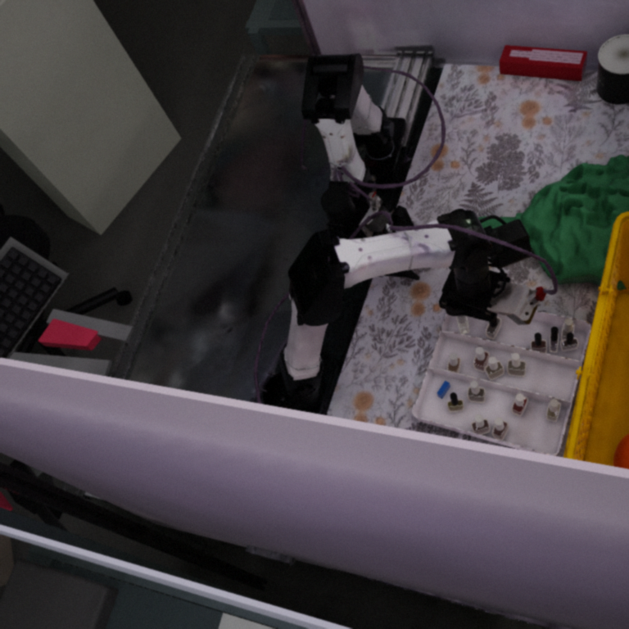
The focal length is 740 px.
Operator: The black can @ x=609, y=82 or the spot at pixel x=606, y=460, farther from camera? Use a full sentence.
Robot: Comparing the black can @ x=609, y=82 with the spot at pixel x=606, y=460, the object at greater depth is the black can @ x=609, y=82.
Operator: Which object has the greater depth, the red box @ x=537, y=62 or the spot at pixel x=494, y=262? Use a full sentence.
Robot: Checking the red box @ x=537, y=62 against the spot at pixel x=494, y=262, the farther from the camera turns out to be the red box @ x=537, y=62.
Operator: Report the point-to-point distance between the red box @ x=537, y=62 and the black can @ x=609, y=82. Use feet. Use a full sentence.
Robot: A straight line from the red box @ x=537, y=62 to the black can @ x=609, y=82 would be 0.6 feet long.
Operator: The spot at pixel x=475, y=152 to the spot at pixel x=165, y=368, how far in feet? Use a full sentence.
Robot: The distance from the spot at pixel x=475, y=152 to the spot at pixel x=165, y=368 is 2.7 feet.
